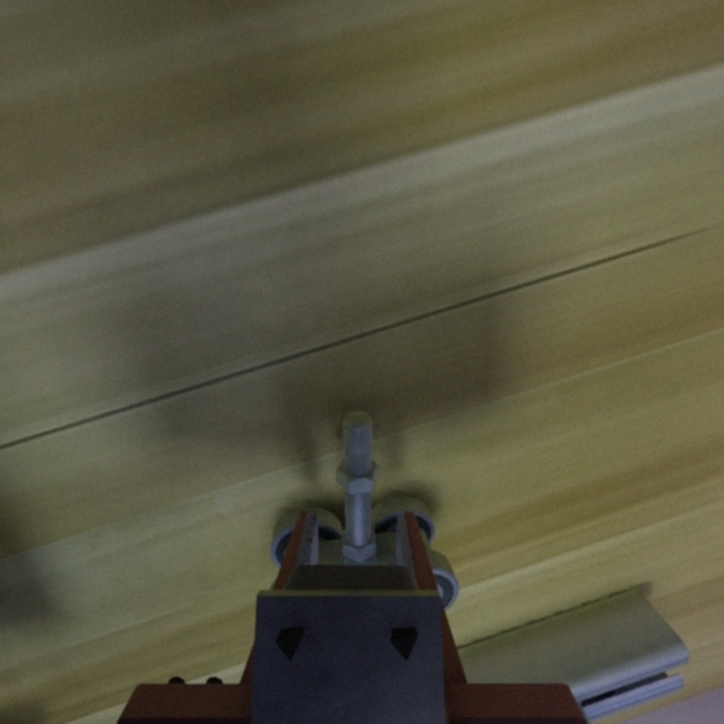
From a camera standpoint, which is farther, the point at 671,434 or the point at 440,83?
the point at 671,434

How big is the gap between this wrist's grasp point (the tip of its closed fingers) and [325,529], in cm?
3.3

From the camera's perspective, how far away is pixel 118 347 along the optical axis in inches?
5.47

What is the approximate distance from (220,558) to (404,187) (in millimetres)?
189

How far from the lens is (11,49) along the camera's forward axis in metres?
0.103

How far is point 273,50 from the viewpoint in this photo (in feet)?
0.367

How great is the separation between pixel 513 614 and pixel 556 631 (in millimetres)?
29

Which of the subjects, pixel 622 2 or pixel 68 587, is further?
pixel 68 587

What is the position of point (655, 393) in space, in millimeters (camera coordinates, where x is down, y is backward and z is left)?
(16, -189, -148)

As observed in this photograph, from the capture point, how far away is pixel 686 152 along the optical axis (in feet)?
0.470

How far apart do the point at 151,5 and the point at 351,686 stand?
0.163 metres

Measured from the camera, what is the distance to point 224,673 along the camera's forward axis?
0.733ft

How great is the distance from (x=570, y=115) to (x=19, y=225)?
187 millimetres

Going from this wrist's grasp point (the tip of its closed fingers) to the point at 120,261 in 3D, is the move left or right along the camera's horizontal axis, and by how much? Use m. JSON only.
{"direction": "left", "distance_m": 0.080}

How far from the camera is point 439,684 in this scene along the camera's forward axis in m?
0.053

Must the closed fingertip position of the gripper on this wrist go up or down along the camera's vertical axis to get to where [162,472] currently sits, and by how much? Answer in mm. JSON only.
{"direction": "up", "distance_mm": 20}

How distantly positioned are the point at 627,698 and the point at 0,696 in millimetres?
362

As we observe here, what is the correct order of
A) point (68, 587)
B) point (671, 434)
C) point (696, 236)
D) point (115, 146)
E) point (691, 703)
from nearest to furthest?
point (115, 146)
point (696, 236)
point (68, 587)
point (671, 434)
point (691, 703)

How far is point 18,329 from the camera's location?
0.430 ft

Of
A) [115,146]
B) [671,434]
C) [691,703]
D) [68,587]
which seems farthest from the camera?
[691,703]

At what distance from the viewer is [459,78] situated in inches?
4.81

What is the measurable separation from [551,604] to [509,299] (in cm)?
21.8

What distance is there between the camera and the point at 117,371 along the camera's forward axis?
0.467ft

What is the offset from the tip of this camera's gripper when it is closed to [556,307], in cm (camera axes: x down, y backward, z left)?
(-9.1, -1.2, -8.5)

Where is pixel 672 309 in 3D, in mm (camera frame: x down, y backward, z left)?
(-24, -171, -141)

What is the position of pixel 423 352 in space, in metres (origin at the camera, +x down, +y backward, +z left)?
(-0.004, -0.160, -0.026)

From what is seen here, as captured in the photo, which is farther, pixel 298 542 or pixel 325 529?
pixel 325 529
